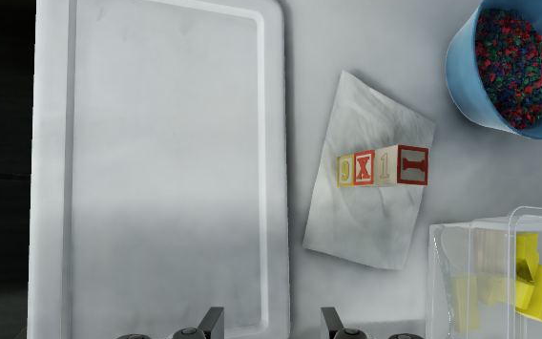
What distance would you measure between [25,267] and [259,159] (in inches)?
46.96

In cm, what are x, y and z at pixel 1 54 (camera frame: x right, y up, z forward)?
(-88.1, 37.5, 118.1)

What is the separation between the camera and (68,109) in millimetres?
275

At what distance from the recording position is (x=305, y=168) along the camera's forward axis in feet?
1.150

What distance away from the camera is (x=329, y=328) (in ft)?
0.489

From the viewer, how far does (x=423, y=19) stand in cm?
41.1

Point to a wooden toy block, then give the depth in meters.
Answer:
(366,167), 0.306 meters

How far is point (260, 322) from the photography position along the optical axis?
31.6 centimetres

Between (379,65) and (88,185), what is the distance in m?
0.309

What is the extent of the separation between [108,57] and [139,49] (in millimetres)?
26

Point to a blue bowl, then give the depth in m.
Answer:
(466,72), 0.365 m

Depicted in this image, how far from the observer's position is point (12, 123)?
1.181 metres

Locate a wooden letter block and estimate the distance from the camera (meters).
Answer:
[413,165], 0.273 meters

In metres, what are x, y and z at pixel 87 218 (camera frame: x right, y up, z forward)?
(-0.142, -0.038, 0.279)

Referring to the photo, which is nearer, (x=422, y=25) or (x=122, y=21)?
(x=122, y=21)

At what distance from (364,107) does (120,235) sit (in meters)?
0.258

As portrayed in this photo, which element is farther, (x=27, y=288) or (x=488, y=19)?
(x=27, y=288)

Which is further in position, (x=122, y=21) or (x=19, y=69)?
(x=19, y=69)

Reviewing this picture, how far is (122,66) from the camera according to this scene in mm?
291

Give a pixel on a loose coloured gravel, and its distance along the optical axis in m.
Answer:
[489,77], 0.382 m

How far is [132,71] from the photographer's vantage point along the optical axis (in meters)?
0.294
